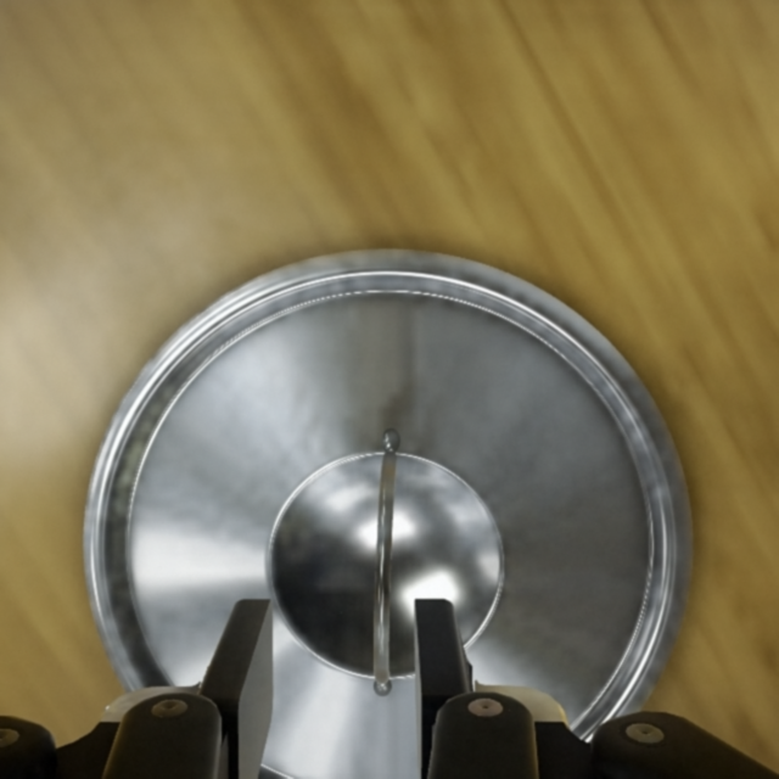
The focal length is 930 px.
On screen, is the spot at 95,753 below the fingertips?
Yes.
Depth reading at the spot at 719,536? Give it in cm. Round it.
19 cm.
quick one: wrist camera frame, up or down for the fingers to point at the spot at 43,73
Up.
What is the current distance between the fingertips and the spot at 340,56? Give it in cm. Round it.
11 cm.
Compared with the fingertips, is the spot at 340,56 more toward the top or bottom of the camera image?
Top.
